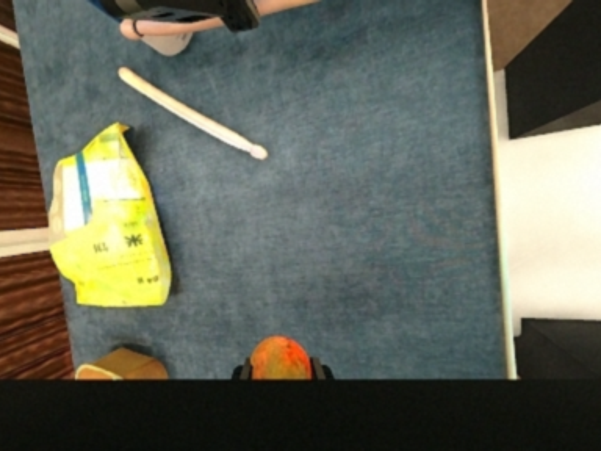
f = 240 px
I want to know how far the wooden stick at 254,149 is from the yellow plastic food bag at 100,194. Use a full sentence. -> Measured in 3D, the distance from the wooden stick at 254,149 to the yellow plastic food bag at 100,194 is 7.8 inches.
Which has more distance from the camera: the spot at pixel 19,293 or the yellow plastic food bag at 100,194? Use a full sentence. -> Of the yellow plastic food bag at 100,194 and the spot at pixel 19,293, the camera is farther from the spot at pixel 19,293.
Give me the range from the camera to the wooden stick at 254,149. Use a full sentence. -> By my estimate, the wooden stick at 254,149 is 10.0 inches from the camera.
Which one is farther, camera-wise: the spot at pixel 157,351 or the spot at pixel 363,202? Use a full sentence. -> From the camera's viewpoint, the farther of the spot at pixel 157,351 and the spot at pixel 363,202 is the spot at pixel 157,351.
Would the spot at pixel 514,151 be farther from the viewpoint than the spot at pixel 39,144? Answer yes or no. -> Yes.
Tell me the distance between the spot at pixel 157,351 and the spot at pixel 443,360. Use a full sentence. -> The straight-line distance between the spot at pixel 157,351 and the spot at pixel 443,360 is 14.4 inches.
